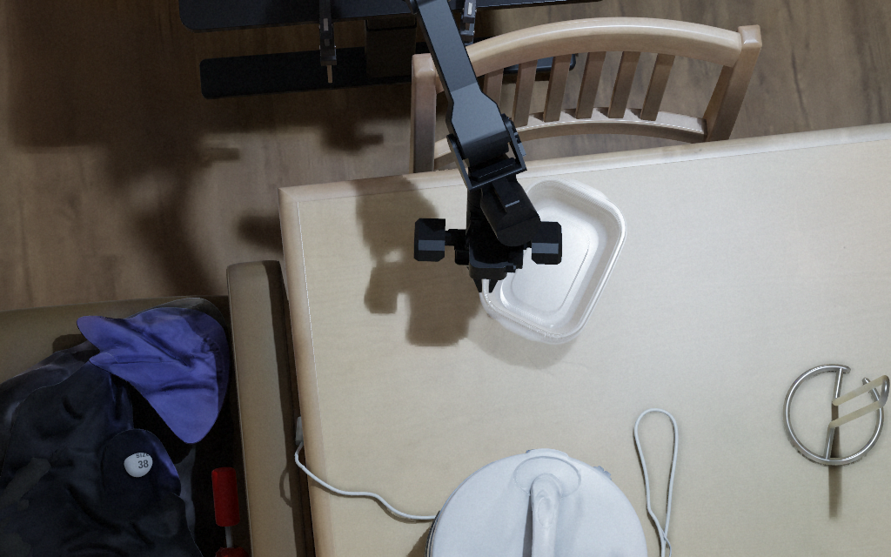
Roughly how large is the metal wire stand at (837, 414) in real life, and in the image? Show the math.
Physical span ~ 13.4 cm
Edge pixels: (784, 404), (883, 424)
Apparent span = sqrt((883 - 784)**2 + (424 - 404)**2) = 101 px
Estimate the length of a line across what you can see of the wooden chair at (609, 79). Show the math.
Physical span ~ 36.5 cm
Edge pixels: (484, 78), (749, 81)
Apparent span = sqrt((749 - 484)**2 + (81 - 78)**2) = 265 px
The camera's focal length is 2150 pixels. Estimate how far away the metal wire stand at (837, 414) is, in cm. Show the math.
Depth = focal length * physical span / apparent span = 2150 * 13.4 / 101 = 285.2 cm
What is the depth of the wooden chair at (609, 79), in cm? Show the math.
Depth = focal length * physical span / apparent span = 2150 * 36.5 / 265 = 296.1 cm
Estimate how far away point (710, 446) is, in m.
2.85
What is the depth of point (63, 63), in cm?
370.2
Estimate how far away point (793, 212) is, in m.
2.91
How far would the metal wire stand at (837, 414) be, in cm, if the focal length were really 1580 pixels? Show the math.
Depth = focal length * physical span / apparent span = 1580 * 13.4 / 101 = 209.6 cm
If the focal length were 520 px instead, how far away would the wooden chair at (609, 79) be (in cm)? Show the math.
Depth = focal length * physical span / apparent span = 520 * 36.5 / 265 = 71.6 cm
